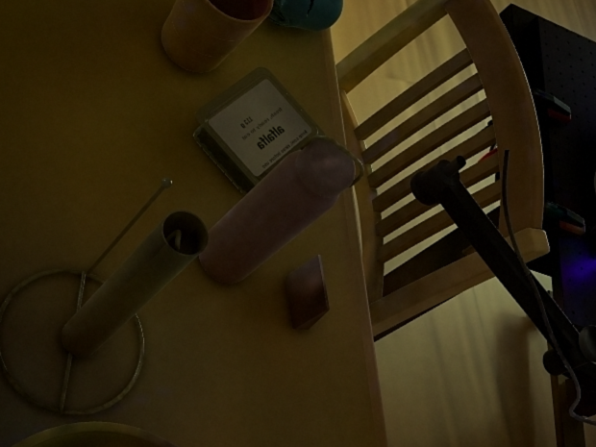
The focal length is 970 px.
Tell me which of the pink bottle seen at (x=250, y=228) and the cylinder seen at (x=191, y=234) is more distant from the lens. Return JSON. -> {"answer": "pink bottle"}
Order the point at (x=452, y=408) and the dining chair seen at (x=524, y=180) by distance to the camera: which is closest? Return JSON. -> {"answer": "dining chair seen at (x=524, y=180)"}
How far from the camera would you say the small packet seen at (x=308, y=307) is, in centimetres? Return JSON. -> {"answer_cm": 113.2}
